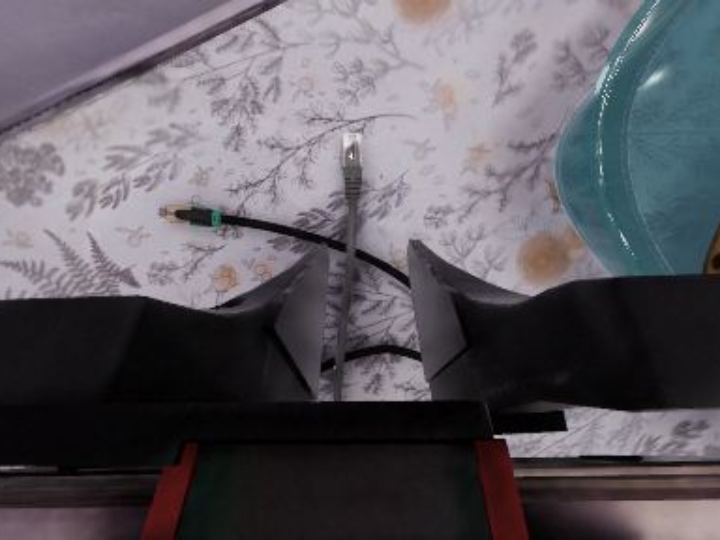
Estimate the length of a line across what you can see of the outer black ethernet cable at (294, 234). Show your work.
Real size: about 8.6 cm
Edge pixels: (221, 217), (346, 246)
Size in pixels = sqrt((346 - 221)^2 + (246 - 217)^2) = 128 px
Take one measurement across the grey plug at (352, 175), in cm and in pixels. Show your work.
Real size: about 4.3 cm
Edge pixels: (352, 133), (352, 200)
Size in pixels = 200 - 133 = 67 px
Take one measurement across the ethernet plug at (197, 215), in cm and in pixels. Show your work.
Real size: about 4.1 cm
Edge pixels: (157, 212), (221, 218)
Size in pixels = sqrt((221 - 157)^2 + (218 - 212)^2) = 64 px
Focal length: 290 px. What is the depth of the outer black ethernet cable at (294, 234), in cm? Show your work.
Depth = focal length * real size / size in pixels = 290 * 8.6 / 128 = 19.5 cm
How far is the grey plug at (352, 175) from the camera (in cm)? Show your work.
Depth = focal length * real size / size in pixels = 290 * 4.3 / 67 = 18.6 cm
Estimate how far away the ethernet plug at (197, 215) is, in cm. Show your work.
Depth = focal length * real size / size in pixels = 290 * 4.1 / 64 = 18.6 cm
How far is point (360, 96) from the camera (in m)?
0.20
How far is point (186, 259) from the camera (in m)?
0.20
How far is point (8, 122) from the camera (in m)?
0.21
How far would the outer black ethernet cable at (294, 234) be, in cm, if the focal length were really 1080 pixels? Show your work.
Depth = focal length * real size / size in pixels = 1080 * 8.6 / 128 = 72.6 cm
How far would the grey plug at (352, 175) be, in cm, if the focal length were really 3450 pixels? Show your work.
Depth = focal length * real size / size in pixels = 3450 * 4.3 / 67 = 221.4 cm
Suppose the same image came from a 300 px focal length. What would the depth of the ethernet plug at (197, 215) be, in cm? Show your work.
Depth = focal length * real size / size in pixels = 300 * 4.1 / 64 = 19.2 cm
